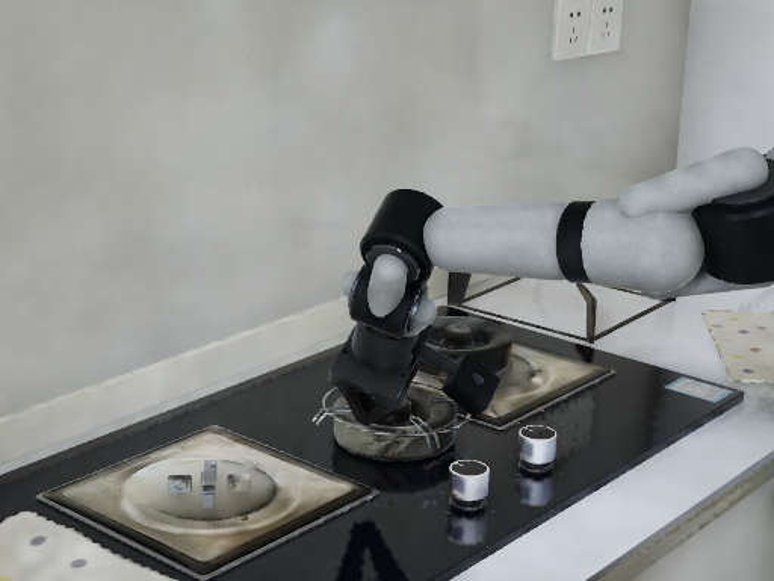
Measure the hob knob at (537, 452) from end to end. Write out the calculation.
Real size: about 4.5 cm
Endpoints: (537, 425), (537, 470)
Size in pixels = 470 - 425 = 45 px
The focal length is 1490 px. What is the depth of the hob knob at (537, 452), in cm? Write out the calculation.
Distance = focal length * real size / size in pixels = 1490 * 4.5 / 45 = 149.0 cm
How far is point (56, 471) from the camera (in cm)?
142.8
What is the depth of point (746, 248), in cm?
107.9
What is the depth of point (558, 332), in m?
1.869
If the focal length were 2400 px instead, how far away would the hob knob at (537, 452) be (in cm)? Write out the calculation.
Distance = focal length * real size / size in pixels = 2400 * 4.5 / 45 = 240.0 cm
